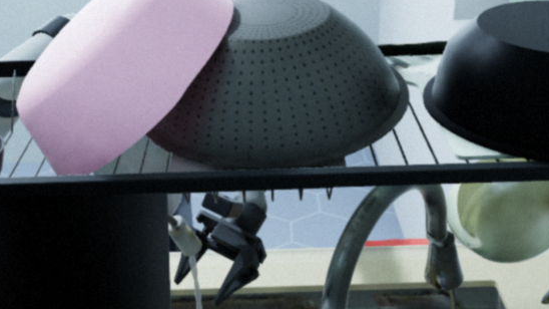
### Say which is nearer to the lens: the chrome tap spout at [361, 228] or the pink basin at [168, 22].
Options: the chrome tap spout | the pink basin
the pink basin

### How big is the depth gap between the spot at pixel [340, 308] and the black dish rack at [195, 183]?
Options: 7.9 cm | 3.7 cm | 17.2 cm
17.2 cm

### Checking: how far is the spot at pixel [137, 187] from my camera right now?
Options: 104.8 cm | 59.8 cm
59.8 cm

### What's the camera's distance to the spot at pixel [287, 10]?
Options: 124.9 cm | 68.8 cm
68.8 cm

### For the spot at pixel [242, 267] and the spot at pixel [379, 103], how much farther from the camera is the first?
Options: 19.1 cm | 35.8 cm | 67.2 cm | 10.2 cm
35.8 cm

### I'd like the distance from the camera to the spot at pixel [73, 115].
Options: 128.4 cm | 266.6 cm | 61.8 cm
61.8 cm

### Say the depth of the spot at pixel [208, 45].
Options: 62.9 cm | 43.3 cm
62.9 cm

